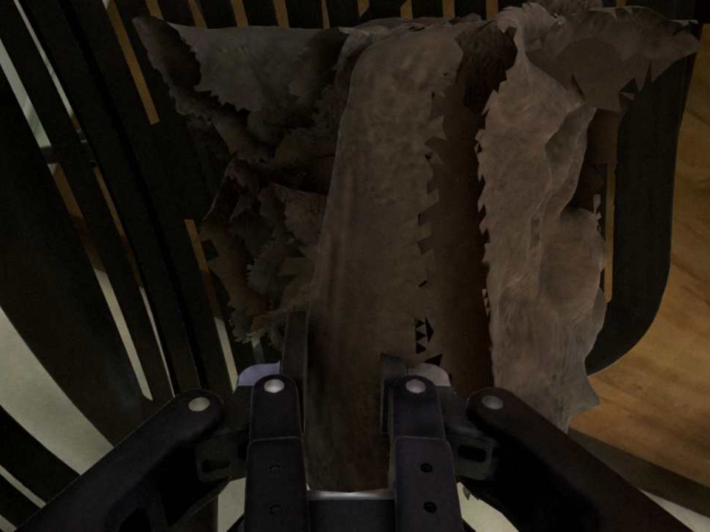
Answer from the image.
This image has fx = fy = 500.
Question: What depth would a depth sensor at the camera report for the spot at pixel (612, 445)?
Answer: 115 cm.

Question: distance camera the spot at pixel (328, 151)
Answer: 25 cm.

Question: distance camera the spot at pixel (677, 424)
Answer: 114 cm.

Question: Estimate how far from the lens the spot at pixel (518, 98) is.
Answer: 14 cm.

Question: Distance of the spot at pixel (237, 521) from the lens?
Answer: 10 cm.

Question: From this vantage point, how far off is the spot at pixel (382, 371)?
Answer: 14 cm.

